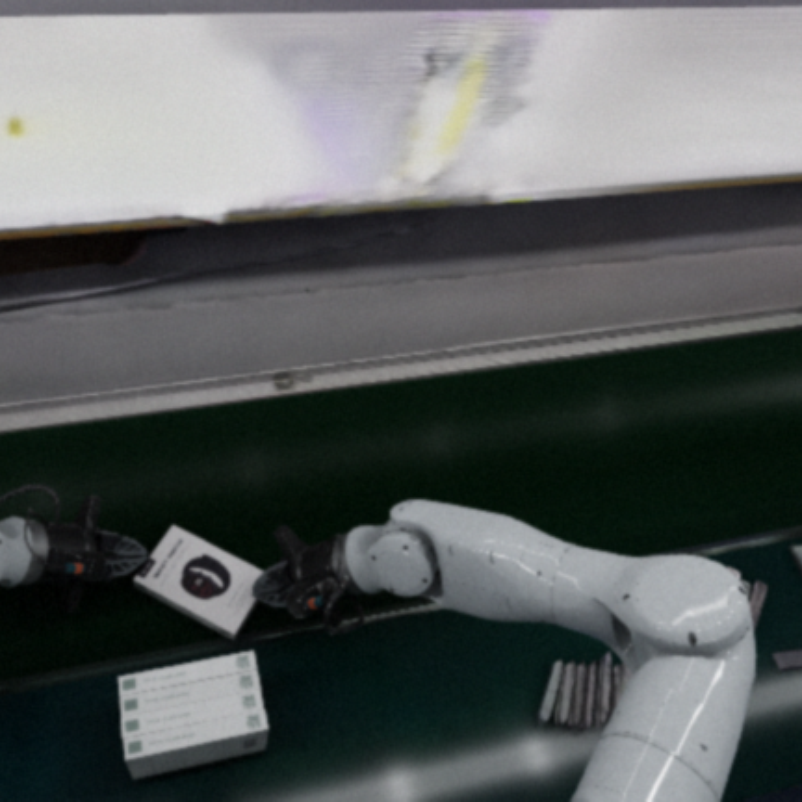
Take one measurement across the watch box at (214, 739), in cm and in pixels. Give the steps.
Physical size ≈ 16.2 cm
Edges: (124, 760), (268, 728)
Size in pixels = √((268 − 124)² + (760 − 728)²) = 148 px
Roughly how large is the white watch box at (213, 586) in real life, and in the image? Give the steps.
Physical size ≈ 16.4 cm
Edges: (152, 553), (254, 608)
Size in pixels = √((254 − 152)² + (608 − 553)²) = 116 px
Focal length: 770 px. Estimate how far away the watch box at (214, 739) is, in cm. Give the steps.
Depth = focal length × physical size / size in pixels = 770 × 16.2 / 148 = 84.3 cm
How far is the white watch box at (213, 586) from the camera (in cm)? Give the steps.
Depth = focal length × physical size / size in pixels = 770 × 16.4 / 116 = 108.9 cm
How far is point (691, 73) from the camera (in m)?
1.165
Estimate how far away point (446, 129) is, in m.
1.006
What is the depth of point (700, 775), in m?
0.570
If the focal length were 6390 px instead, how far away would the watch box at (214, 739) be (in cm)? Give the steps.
Depth = focal length × physical size / size in pixels = 6390 × 16.2 / 148 = 699.4 cm
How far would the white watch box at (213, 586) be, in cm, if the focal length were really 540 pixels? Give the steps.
Depth = focal length × physical size / size in pixels = 540 × 16.4 / 116 = 76.3 cm
